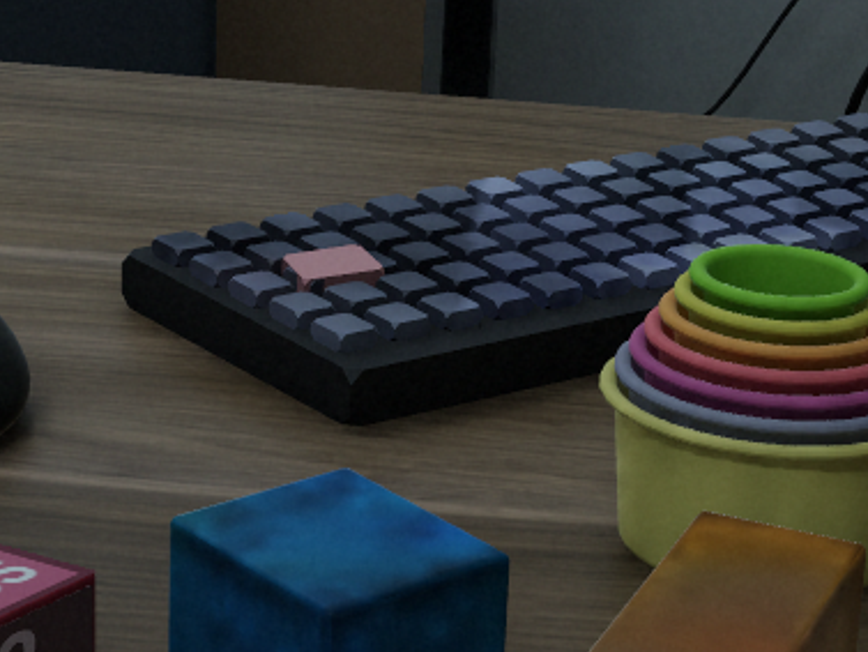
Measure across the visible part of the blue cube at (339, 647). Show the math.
Physical size: about 7.4 cm
Edge pixels: (168, 647), (503, 647)
Size in pixels = 503 - 168 = 335 px
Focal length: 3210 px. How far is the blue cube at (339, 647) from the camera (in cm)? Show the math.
Depth = focal length * physical size / size in pixels = 3210 * 7.4 / 335 = 70.9 cm
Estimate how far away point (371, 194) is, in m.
1.056
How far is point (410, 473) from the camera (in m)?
0.845
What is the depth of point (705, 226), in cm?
96.5
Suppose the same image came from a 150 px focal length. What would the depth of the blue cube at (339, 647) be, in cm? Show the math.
Depth = focal length * physical size / size in pixels = 150 * 7.4 / 335 = 3.3 cm
